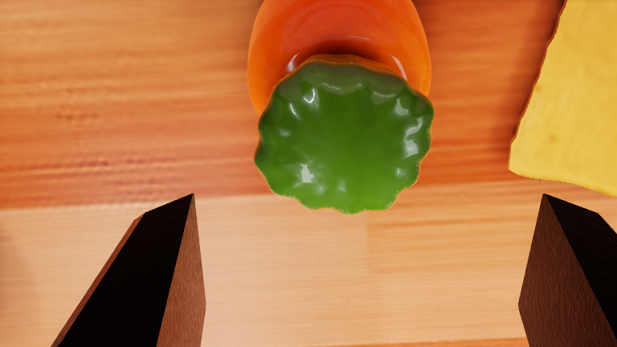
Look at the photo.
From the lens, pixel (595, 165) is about 7.3 inches away.
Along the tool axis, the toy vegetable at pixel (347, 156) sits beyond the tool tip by 0.6 inches.
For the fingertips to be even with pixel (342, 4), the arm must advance 1.5 inches.
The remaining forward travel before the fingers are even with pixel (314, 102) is 0.6 inches.
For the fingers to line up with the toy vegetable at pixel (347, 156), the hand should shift 0.1 inches to the left.
